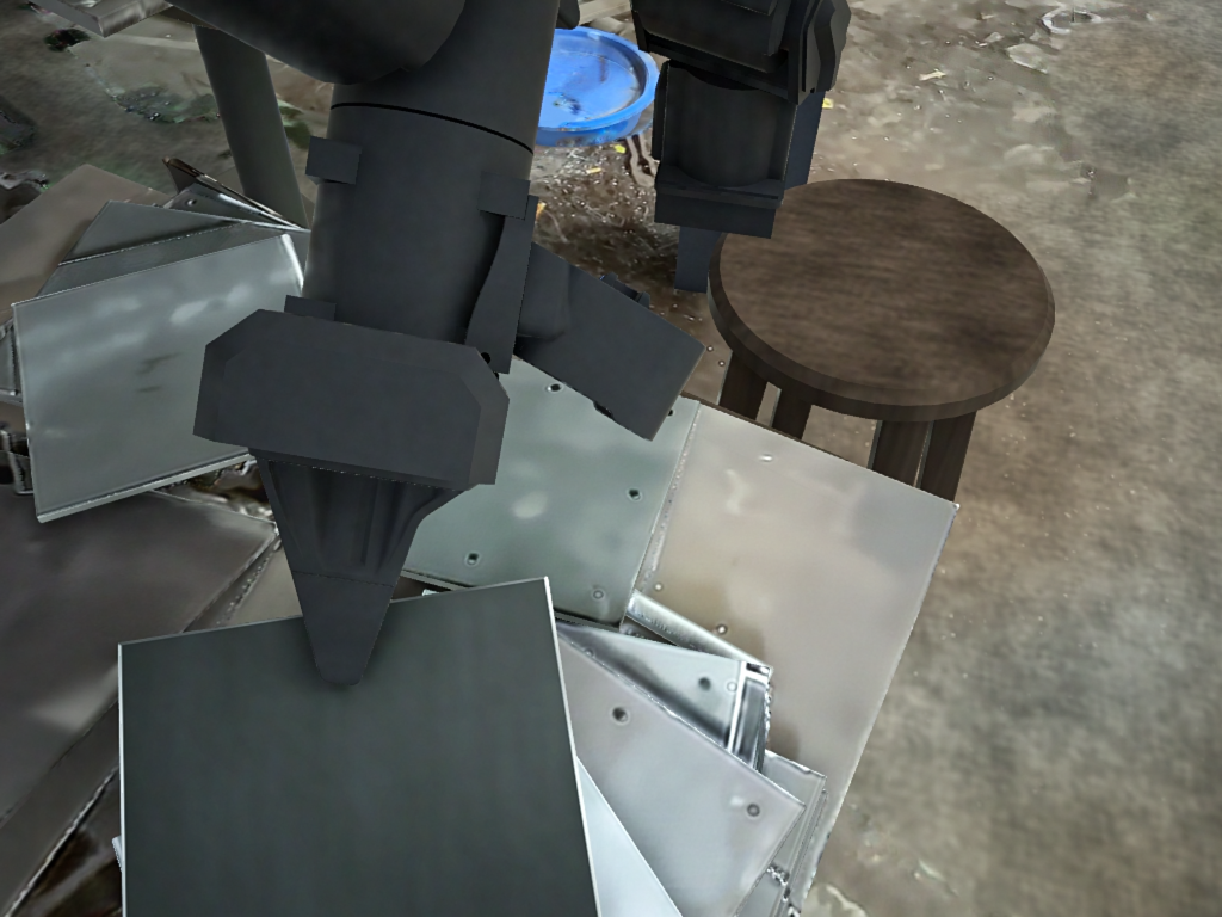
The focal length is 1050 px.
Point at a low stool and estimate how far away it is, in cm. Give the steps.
Pixel: (936, 321)
Edges: (713, 249), (1024, 382)
Size in pixels = sqrt((1024 - 713)**2 + (382 - 249)**2) = 338 px
Actual size ~ 25.7 cm
Depth = focal length * actual size / size in pixels = 1050 * 25.7 / 338 = 79.8 cm
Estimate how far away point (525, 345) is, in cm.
28.5
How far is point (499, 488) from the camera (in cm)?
42.2
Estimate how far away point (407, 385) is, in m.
0.211
